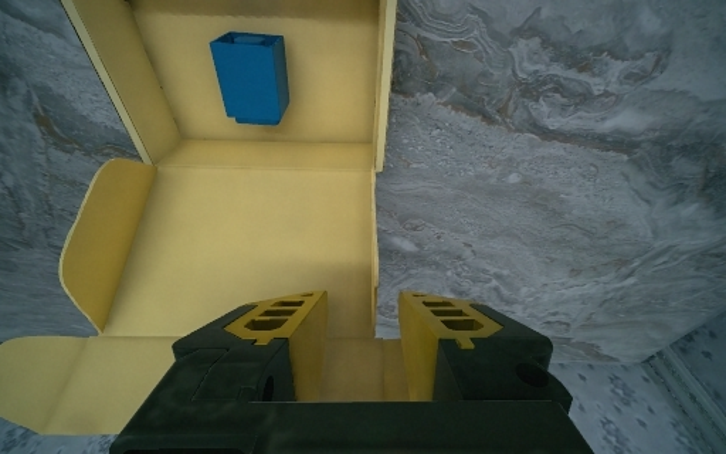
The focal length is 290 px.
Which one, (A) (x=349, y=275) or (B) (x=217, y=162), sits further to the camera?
(B) (x=217, y=162)

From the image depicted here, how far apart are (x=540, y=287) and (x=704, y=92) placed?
0.220m

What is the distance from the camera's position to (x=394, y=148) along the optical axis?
22.6cm

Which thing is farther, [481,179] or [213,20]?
[481,179]

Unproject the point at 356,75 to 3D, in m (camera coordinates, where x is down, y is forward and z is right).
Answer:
(-0.097, 0.189, -0.004)

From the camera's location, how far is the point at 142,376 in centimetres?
13.7

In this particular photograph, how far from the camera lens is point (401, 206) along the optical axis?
0.867 feet

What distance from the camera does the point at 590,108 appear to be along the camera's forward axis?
0.207m

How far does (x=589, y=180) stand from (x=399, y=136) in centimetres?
16.8

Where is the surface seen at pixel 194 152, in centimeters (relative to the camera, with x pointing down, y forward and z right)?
(-5.1, 20.2, -11.5)

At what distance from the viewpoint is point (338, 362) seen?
0.143 metres

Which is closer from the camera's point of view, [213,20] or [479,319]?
[479,319]

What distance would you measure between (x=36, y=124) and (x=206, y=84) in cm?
13.5

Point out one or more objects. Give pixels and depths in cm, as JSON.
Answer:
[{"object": "small blue block", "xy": [246, 90], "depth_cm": 16.4}]

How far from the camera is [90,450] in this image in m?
0.374

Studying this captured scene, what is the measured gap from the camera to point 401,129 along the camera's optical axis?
0.710 ft

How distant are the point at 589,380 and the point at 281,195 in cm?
59.6

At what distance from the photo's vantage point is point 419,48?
0.596 ft
